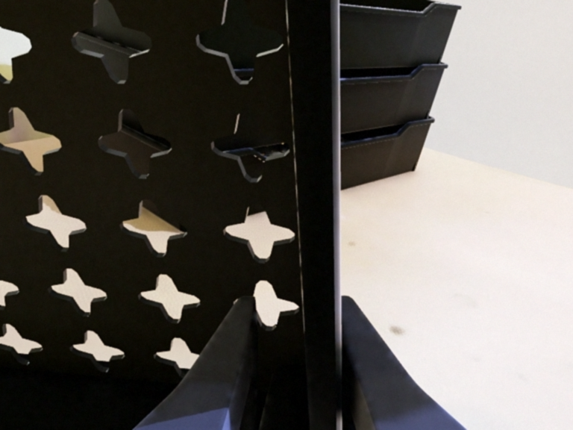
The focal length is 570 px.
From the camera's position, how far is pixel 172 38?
0.354 feet

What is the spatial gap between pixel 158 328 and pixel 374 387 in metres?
0.092

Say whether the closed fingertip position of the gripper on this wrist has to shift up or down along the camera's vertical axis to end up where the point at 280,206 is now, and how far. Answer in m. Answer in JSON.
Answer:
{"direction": "up", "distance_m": 0.022}

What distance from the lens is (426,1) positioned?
574 millimetres

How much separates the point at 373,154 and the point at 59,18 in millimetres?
443

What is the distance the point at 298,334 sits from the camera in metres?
0.146

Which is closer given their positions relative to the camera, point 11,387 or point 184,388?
point 184,388

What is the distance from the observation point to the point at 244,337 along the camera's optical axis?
0.089m

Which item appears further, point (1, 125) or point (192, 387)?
point (1, 125)

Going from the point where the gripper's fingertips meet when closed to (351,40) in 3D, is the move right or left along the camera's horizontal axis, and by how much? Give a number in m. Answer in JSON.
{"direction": "right", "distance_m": 0.050}

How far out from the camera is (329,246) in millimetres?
63

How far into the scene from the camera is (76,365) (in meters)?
0.168

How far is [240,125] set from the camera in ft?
1.302

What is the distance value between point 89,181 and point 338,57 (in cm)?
9.2

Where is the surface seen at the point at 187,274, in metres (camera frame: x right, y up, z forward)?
(-0.024, -0.015, 0.141)

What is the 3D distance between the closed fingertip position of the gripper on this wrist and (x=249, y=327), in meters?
0.020

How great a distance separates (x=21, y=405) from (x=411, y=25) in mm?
445

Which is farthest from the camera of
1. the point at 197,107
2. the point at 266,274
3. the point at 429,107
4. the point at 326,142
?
the point at 429,107

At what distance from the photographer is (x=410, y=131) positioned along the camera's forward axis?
56.7 cm

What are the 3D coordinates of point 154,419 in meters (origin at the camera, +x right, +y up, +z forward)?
(-0.016, -0.024, 0.068)

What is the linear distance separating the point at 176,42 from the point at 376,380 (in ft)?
0.236

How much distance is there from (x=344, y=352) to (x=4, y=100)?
89mm

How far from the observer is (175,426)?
0.217ft

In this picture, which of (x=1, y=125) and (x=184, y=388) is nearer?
(x=184, y=388)

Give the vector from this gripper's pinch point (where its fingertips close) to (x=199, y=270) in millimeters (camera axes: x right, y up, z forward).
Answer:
(-23, 7, 28)

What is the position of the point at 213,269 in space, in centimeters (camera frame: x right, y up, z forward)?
(-1.8, -1.3, 13.8)

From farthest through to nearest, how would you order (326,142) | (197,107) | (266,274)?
1. (266,274)
2. (197,107)
3. (326,142)
